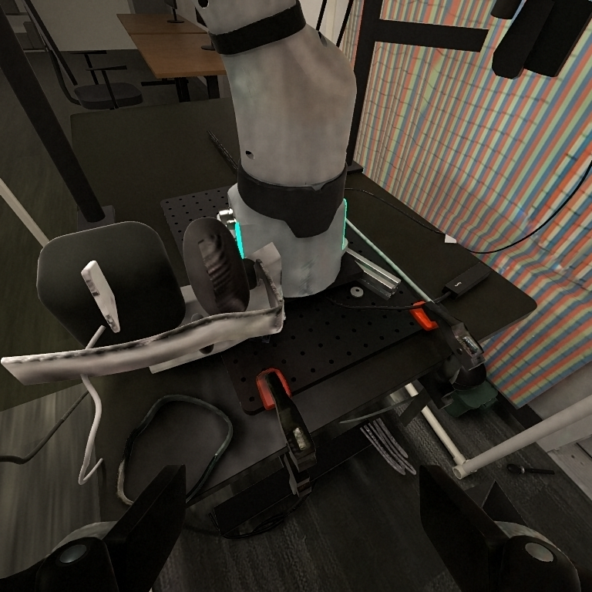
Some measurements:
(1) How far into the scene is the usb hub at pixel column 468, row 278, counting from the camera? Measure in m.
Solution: 0.453 metres
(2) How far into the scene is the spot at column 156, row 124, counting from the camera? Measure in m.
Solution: 0.857 metres
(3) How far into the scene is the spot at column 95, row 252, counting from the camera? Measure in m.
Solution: 0.217 metres
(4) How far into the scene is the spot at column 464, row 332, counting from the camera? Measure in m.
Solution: 0.347 metres
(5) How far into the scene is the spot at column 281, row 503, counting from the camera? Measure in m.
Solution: 1.002 metres
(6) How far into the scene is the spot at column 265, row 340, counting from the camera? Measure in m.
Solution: 0.364 metres
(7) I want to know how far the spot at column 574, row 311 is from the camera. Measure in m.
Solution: 0.848 metres
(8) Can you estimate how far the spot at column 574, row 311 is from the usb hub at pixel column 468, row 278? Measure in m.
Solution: 0.669 metres
